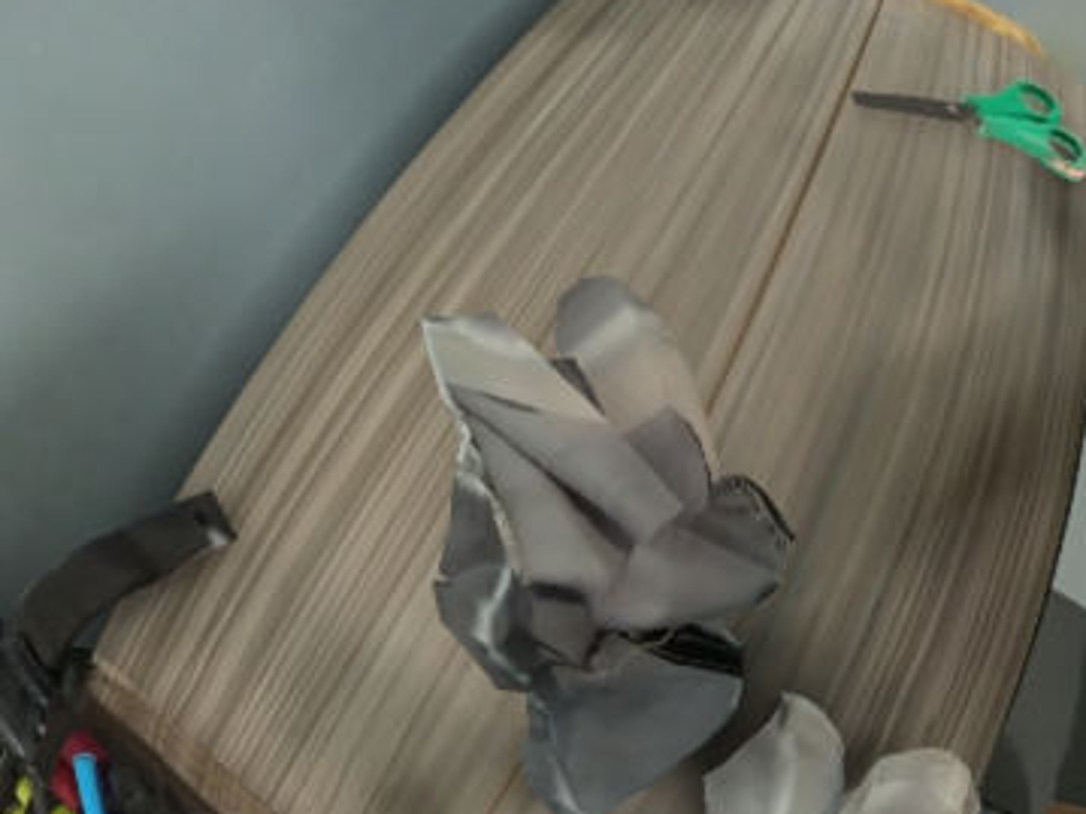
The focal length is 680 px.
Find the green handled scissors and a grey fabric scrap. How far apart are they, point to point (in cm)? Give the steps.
Green handled scissors: pixel (1042, 128), depth ≈ 24.8 cm
Grey fabric scrap: pixel (594, 585), depth ≈ 14.6 cm
Difference across the image ≈ 31.2 cm
Depth difference = 24.8 − 14.6 = 10.2 cm
Distance = √(difference across the image² + depth difference²) = √(31.2² + 10.2²) = 32.8 cm
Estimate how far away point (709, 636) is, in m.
0.16
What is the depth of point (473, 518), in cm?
16.4
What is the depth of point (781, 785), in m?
0.15
